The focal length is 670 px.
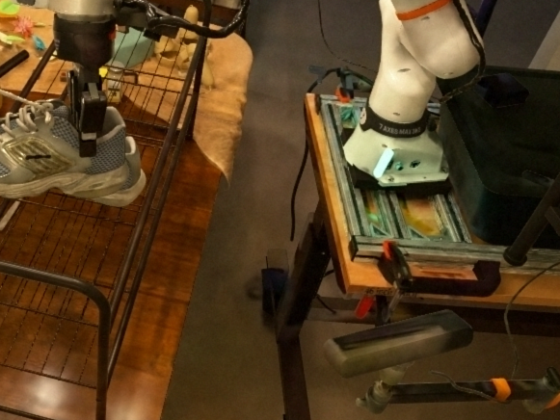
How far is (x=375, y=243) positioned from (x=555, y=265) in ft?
1.096

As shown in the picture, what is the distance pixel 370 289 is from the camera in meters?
1.352

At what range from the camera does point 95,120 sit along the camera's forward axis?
2.481 ft

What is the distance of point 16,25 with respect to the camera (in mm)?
1755

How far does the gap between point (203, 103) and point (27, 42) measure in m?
0.551

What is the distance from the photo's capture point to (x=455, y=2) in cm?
117.0

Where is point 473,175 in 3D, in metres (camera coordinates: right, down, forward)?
(0.379, -0.073, 1.432)

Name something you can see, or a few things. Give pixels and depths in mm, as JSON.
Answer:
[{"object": "sneaker", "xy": [16, 152], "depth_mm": 780}, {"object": "wire shoe rack", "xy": [2, 266], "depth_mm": 782}]

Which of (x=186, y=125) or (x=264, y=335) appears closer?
(x=186, y=125)

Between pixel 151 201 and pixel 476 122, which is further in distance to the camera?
pixel 476 122

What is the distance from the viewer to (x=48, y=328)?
120.0 centimetres

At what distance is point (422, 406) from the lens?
2.202 metres

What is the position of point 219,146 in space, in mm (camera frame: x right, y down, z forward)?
(-151, -156, 1638)

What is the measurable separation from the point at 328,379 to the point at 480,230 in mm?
910

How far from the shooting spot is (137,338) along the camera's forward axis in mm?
1230

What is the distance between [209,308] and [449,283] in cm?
109.3

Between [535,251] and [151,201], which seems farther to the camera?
[535,251]

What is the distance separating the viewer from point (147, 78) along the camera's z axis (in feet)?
5.786
